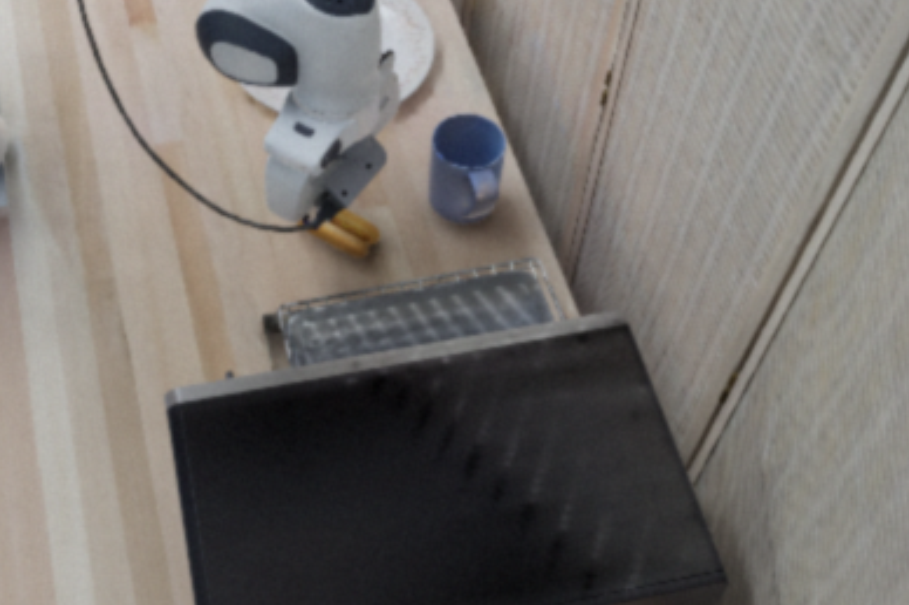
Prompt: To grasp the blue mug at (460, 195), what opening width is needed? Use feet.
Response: 0.3

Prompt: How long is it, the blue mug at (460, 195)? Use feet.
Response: 0.4

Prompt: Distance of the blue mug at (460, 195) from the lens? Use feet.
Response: 5.1

